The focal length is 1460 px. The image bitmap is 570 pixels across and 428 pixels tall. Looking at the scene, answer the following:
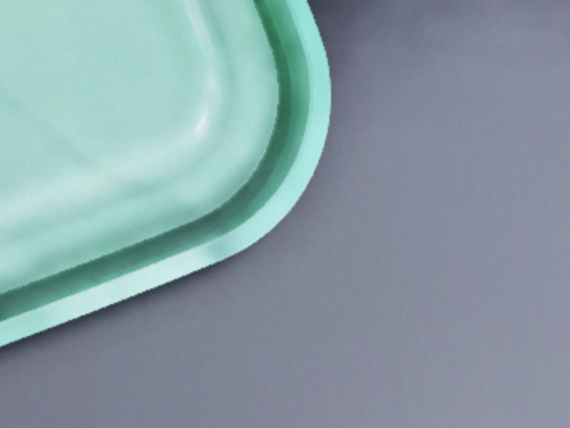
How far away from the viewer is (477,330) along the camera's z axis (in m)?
0.190

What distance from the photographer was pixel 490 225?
19.4 centimetres

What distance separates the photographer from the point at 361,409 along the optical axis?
18.3 centimetres

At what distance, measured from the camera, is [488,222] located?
0.195 metres

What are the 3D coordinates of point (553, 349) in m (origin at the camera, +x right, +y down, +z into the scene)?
(0.036, 0.018, 0.193)

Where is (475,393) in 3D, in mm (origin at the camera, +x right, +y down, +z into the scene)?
(25, 23, 188)

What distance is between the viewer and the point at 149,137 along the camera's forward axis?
17.8 centimetres

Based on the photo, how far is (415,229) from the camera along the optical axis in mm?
191

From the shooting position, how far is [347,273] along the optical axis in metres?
0.187

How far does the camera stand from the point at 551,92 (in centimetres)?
20.2

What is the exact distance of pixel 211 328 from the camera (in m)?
0.180
